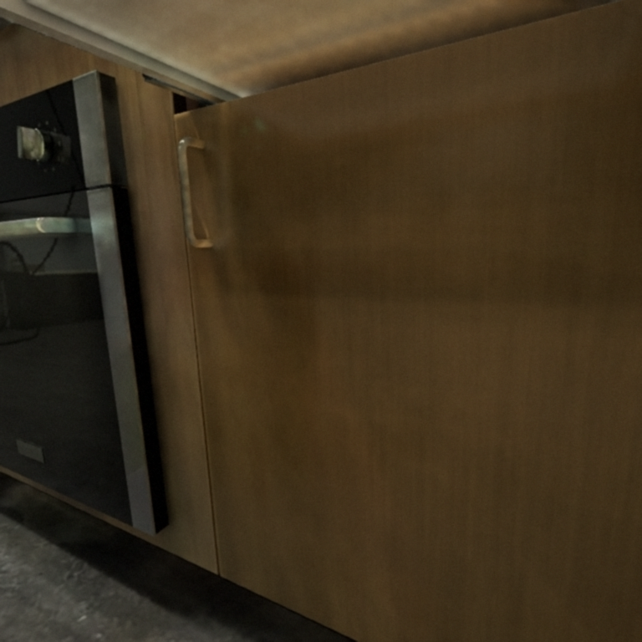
For this image, is the oven knob at (30,146) less than 10 inches away from the camera?
A. No
B. Yes
A. No
Give an estimate of the distance between the surface at (33,182) and the surface at (552,506).
A. 13.0 inches
B. 27.3 inches
B. 27.3 inches
please estimate depth for the surface at (177,173)
A. 10.1 inches
B. 3.3 inches
C. 5.8 inches
D. 17.8 inches
D. 17.8 inches
Depth of the surface at (33,182) minus depth of the surface at (282,349)?
A. 1.2 inches
B. 2.3 inches
C. 4.5 inches
D. 0.6 inches
C. 4.5 inches
Compare the surface at (447,114) with the surface at (270,308): which one is closer to the camera?
A. the surface at (447,114)
B. the surface at (270,308)
A. the surface at (447,114)
